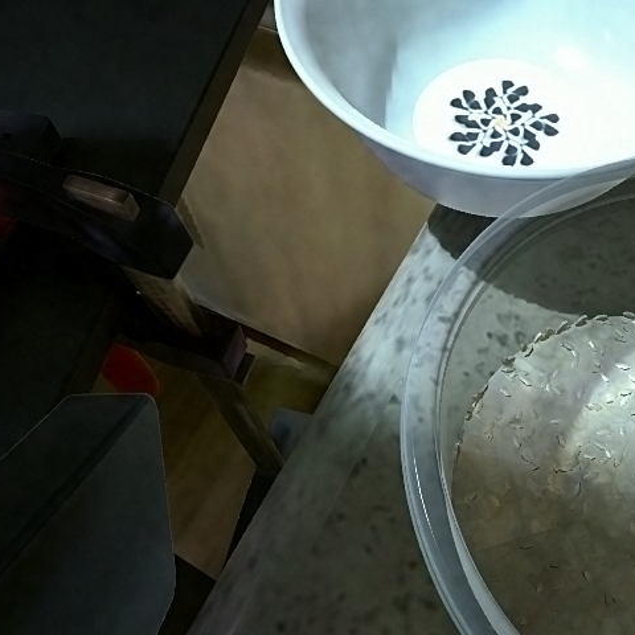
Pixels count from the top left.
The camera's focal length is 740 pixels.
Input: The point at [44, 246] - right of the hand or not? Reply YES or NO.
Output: NO
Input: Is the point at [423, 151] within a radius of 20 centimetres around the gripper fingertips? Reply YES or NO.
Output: YES
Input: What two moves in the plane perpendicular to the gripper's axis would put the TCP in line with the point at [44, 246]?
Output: 13.7 centimetres to the left; 2.0 centimetres down
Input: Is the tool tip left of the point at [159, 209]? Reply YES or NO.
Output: NO
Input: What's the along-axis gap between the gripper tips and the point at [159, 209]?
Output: roughly 16.5 centimetres
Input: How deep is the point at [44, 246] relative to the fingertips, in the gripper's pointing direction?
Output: roughly 20.2 centimetres
